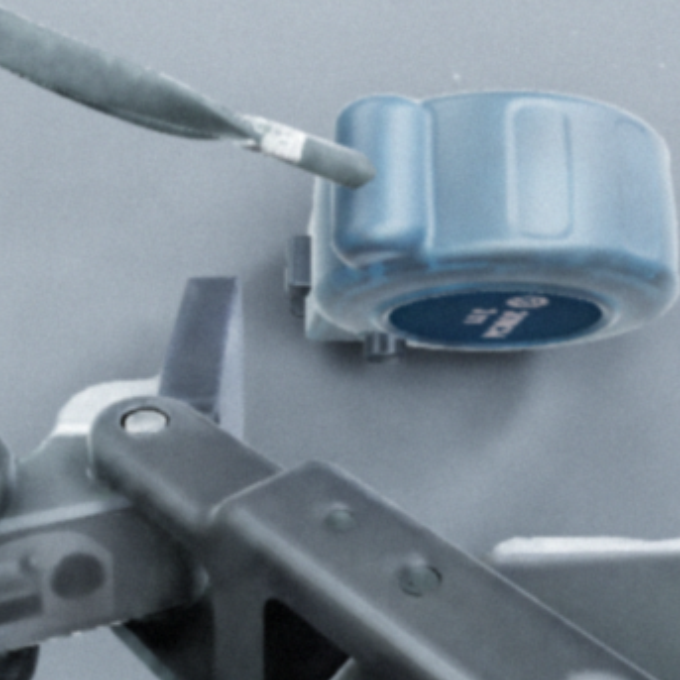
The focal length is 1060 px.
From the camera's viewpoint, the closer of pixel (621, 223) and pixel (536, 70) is pixel (621, 223).
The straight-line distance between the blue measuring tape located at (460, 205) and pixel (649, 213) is 3 cm.
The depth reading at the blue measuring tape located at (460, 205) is 15 cm.
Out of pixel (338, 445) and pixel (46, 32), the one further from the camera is pixel (338, 445).
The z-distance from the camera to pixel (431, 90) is 22 cm.
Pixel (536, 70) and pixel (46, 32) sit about 13 cm from each other.
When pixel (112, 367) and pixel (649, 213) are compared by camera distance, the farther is pixel (112, 367).
